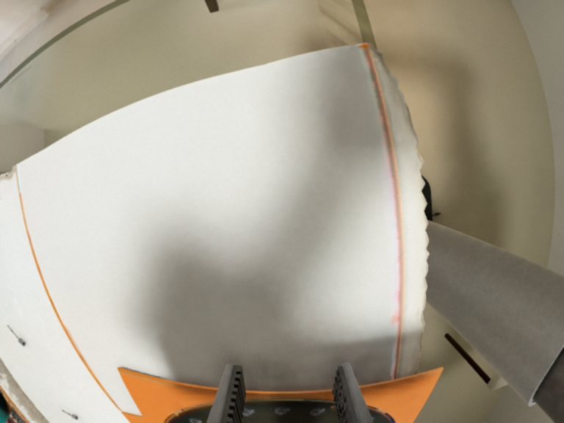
Depth-wise, along the approach, point <124, 127> lies in front of the fingers by 1 centimeter.
In the camera picture, the jaws need to travel toward point <124, 127> by going up.
From the end effector fingertips to point <315, 95> it is 13 centimeters.
